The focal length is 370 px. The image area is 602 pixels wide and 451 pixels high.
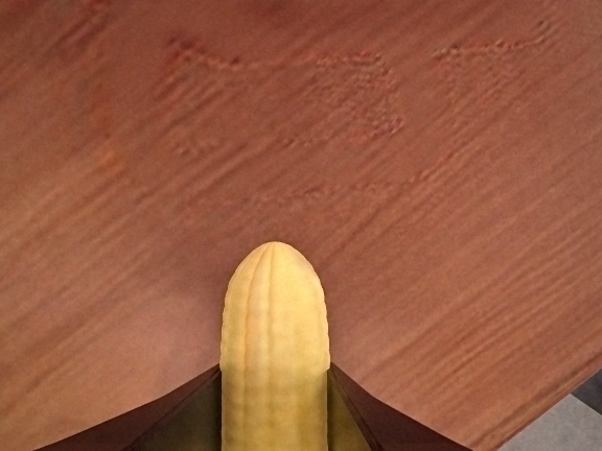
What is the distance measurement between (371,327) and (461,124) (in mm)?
81

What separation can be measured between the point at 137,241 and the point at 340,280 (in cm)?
7.5

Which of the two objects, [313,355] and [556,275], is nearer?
[313,355]

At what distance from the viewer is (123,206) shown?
13.1 cm

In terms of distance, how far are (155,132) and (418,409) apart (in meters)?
0.142

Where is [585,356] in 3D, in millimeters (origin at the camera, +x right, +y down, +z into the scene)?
(111, 51, 147)

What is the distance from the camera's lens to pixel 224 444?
3.93 inches

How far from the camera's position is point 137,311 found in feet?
0.442

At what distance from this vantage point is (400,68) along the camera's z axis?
13.3 cm

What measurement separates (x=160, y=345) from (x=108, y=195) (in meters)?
0.057

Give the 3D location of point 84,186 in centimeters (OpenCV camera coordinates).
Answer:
(-7.6, -1.4, 13.0)

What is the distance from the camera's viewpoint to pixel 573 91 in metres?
0.138

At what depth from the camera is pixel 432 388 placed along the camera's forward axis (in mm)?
144

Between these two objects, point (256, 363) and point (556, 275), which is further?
point (556, 275)

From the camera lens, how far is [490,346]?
0.474ft

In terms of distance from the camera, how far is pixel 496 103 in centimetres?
13.6
